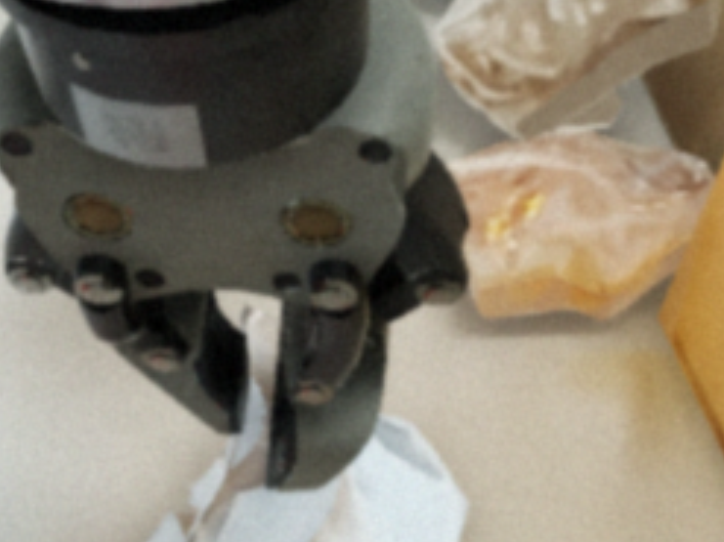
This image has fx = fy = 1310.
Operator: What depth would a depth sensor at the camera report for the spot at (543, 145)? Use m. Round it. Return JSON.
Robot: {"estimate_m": 0.44}
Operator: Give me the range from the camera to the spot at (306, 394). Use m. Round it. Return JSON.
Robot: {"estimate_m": 0.26}
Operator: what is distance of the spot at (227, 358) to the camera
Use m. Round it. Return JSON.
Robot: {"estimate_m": 0.30}
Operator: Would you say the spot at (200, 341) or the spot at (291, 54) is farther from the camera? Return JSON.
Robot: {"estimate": "spot at (200, 341)"}
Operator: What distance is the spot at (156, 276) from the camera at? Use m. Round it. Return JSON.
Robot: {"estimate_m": 0.25}
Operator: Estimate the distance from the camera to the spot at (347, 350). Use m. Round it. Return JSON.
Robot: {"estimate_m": 0.25}
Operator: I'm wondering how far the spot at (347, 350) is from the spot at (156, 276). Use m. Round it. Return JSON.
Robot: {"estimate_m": 0.04}
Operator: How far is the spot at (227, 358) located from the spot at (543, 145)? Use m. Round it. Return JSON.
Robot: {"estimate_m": 0.17}
